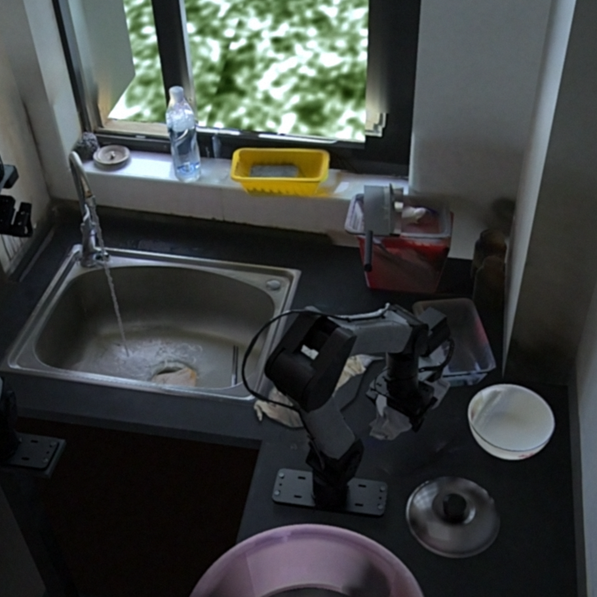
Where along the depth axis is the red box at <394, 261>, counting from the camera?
approx. 1.89 metres
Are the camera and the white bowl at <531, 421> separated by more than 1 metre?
yes
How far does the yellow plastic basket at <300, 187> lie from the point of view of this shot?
approx. 1.97 metres
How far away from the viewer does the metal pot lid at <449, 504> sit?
approx. 1.50 metres
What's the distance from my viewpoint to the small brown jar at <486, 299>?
approx. 1.88 metres
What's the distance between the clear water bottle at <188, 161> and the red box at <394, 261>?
approx. 0.53 metres
